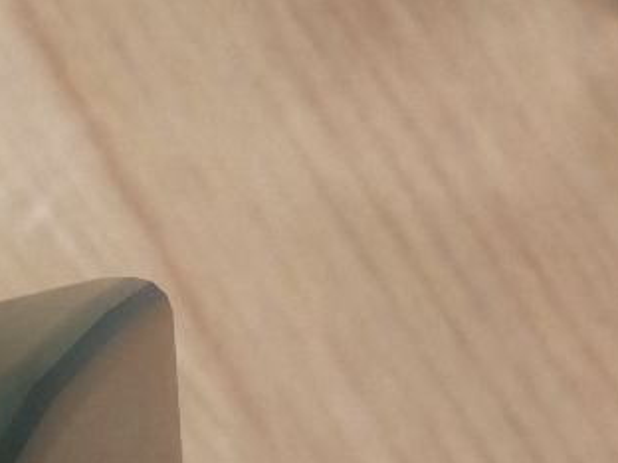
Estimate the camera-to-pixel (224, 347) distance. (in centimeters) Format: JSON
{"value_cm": 17.7}

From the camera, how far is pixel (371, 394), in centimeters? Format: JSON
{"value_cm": 17.4}

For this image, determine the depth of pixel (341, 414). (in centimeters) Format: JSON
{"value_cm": 17.4}

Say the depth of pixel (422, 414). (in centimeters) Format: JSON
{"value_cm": 17.3}

